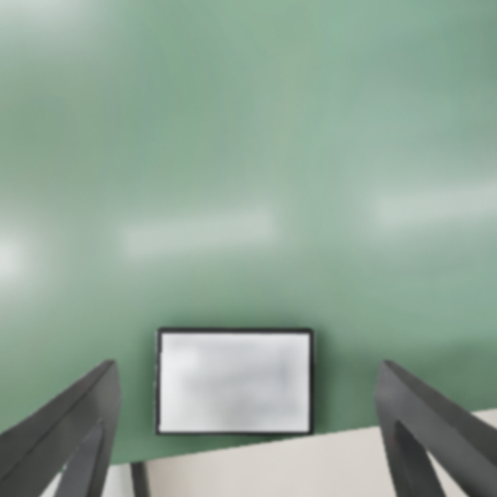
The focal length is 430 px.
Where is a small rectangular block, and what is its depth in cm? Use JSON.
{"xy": [220, 390], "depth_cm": 13.6}
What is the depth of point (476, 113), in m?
0.149
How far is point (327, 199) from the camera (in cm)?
14.6
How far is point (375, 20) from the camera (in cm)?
15.0
